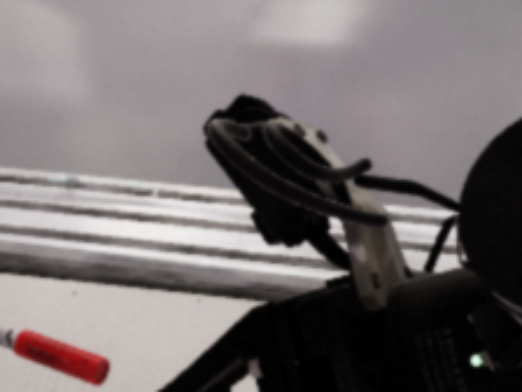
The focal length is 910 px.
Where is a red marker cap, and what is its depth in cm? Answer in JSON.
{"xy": [38, 351], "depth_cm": 38.8}
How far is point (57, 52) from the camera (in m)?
0.871
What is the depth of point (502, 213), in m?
0.230
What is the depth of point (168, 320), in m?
0.608
